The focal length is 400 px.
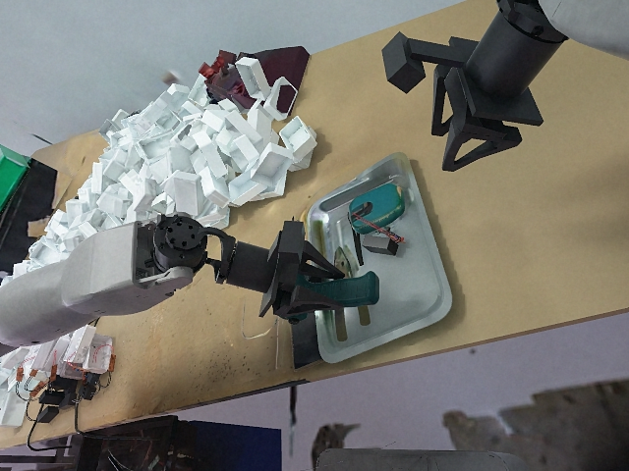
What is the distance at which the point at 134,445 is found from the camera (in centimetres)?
125.6

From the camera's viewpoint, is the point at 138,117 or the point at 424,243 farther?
the point at 138,117

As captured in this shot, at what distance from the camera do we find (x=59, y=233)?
1.168m

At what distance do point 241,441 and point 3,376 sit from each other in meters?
0.736

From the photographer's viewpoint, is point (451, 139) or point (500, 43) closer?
point (500, 43)

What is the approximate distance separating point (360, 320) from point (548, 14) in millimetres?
445

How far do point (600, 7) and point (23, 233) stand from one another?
6.699ft

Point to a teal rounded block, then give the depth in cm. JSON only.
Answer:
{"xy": [390, 203], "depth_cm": 63.8}

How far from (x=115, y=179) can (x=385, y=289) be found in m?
0.935

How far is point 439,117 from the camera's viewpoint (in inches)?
17.28

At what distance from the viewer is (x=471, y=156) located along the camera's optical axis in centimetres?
41.1

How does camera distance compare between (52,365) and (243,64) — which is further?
(52,365)

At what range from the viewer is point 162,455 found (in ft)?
3.756

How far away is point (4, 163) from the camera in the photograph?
59.82 inches

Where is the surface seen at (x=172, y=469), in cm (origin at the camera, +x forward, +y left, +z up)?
(108.1, 38.2, -63.0)

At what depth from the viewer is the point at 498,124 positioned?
368 millimetres

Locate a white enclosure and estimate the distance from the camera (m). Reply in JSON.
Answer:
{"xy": [219, 191], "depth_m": 0.832}

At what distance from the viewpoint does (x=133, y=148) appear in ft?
3.708

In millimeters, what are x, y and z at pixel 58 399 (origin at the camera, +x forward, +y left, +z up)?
(998, 635, -408)
